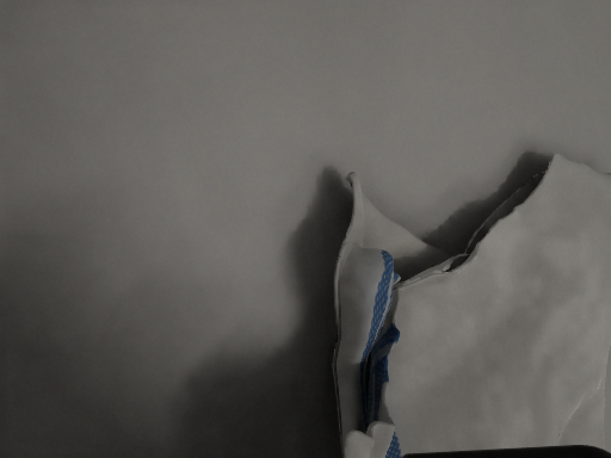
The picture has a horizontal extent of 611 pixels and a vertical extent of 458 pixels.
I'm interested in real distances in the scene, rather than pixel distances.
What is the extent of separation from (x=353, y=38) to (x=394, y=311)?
0.090 metres

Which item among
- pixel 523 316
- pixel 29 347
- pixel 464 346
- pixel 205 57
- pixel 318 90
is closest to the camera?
pixel 29 347

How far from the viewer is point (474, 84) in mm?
203

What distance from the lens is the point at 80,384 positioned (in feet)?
0.387

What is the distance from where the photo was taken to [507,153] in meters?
0.222

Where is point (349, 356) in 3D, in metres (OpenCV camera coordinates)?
(0.013, 0.037, 0.140)

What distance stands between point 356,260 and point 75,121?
0.263 feet

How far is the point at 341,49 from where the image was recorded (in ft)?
0.521

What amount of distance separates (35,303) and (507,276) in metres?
0.167

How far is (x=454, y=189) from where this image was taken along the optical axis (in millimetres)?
200

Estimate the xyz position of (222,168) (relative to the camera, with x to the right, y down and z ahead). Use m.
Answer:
(-0.023, -0.017, 0.136)

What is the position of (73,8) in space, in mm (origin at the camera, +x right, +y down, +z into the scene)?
(-53, -50, 111)

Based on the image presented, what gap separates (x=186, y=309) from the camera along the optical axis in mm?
133

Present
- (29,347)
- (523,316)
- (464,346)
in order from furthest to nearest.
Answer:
(523,316), (464,346), (29,347)

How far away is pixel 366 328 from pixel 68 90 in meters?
0.096

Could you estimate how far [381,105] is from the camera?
0.563 feet

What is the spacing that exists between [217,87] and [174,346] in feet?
0.235

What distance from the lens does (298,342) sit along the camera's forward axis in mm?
157

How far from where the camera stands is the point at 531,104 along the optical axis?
0.758 ft

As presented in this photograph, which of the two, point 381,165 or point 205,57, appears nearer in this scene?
point 205,57

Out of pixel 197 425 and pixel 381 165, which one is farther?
pixel 381 165

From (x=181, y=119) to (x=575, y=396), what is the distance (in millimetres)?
234
